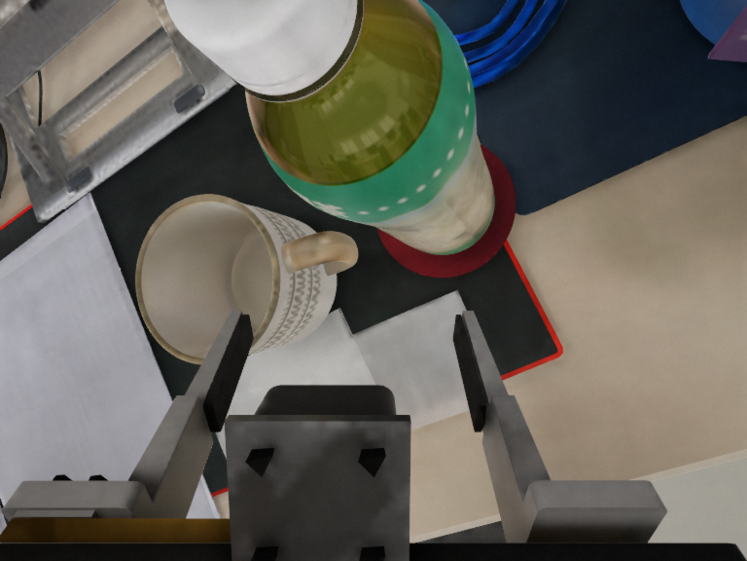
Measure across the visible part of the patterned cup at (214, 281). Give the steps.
True size ≈ 10.9 cm
Edge pixels: (138, 257), (325, 316)
Size in the image = √((325 - 138)² + (316 - 257)²) = 196 px
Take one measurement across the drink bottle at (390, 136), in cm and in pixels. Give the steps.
True size ≈ 5.2 cm
Edge pixels: (296, 194), (473, 87)
Size in the image = √((473 - 296)² + (194 - 87)²) = 207 px
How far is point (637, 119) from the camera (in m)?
0.238
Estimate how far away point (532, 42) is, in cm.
24.7
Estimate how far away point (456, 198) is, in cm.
15.0
